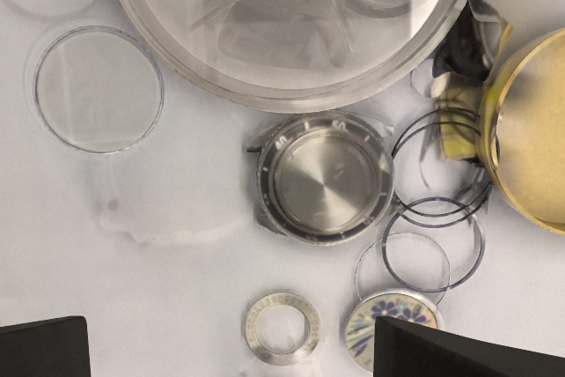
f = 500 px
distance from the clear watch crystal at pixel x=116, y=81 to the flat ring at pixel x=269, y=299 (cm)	7.7
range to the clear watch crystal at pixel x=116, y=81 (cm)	13.9
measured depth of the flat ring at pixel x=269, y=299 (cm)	15.2
